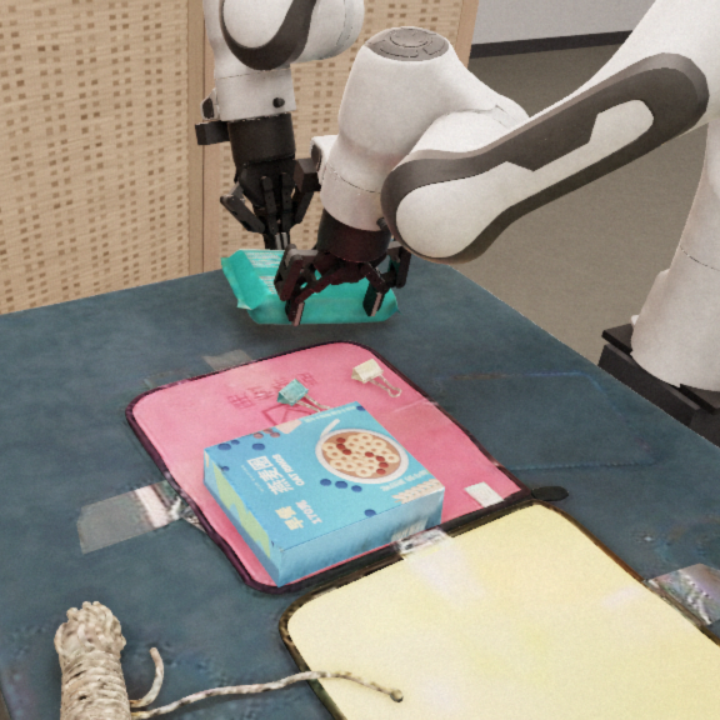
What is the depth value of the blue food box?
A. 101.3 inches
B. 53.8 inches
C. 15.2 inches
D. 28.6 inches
D
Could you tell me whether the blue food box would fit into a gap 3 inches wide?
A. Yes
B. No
B
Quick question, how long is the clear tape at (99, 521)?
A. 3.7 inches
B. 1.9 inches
A
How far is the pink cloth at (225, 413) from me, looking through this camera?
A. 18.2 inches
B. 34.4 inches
B
